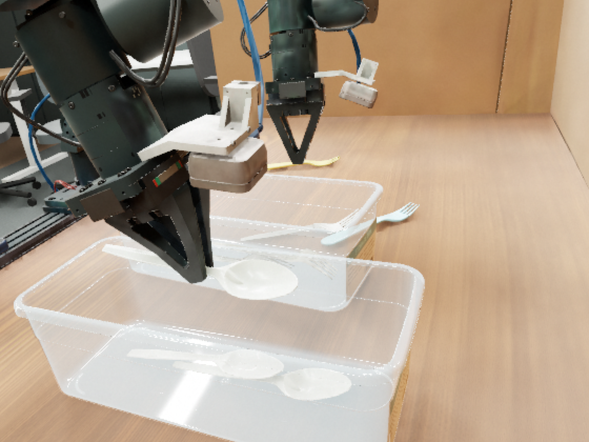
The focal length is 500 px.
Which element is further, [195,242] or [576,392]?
[576,392]

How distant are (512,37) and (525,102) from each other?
13.9 centimetres

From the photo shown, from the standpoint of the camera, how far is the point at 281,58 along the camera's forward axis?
0.597 metres

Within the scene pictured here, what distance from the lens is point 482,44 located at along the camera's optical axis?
109.5 centimetres

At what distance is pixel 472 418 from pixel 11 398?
39.2cm

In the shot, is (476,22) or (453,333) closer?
(453,333)

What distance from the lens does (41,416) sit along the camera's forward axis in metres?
0.411

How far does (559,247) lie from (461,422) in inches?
11.99

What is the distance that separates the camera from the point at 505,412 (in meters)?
0.384

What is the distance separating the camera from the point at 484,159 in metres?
0.885

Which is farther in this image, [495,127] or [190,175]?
[495,127]

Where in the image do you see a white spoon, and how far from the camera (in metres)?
(279,283), 0.369 metres

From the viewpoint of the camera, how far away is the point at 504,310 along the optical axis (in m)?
0.496

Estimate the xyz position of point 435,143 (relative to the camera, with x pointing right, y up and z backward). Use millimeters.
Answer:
(270, 149, -991)

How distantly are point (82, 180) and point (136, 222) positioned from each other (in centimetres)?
56.2

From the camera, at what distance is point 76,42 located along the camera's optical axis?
298mm

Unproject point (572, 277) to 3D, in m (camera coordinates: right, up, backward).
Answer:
(0.285, -0.058, -0.539)

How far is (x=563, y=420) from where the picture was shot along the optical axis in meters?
0.374
